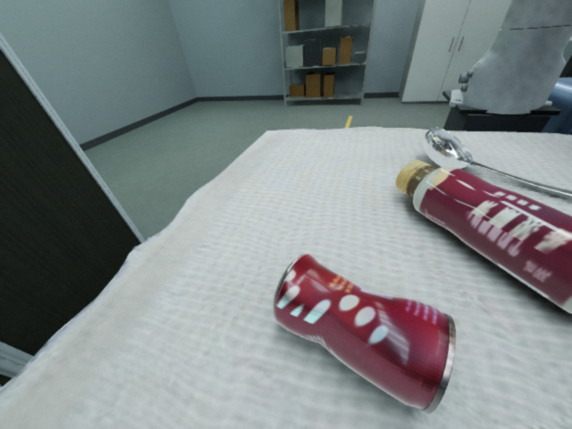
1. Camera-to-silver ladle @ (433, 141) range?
About 286 mm
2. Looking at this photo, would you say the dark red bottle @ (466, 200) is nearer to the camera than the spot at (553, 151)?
Yes
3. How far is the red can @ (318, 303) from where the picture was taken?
About 122 mm
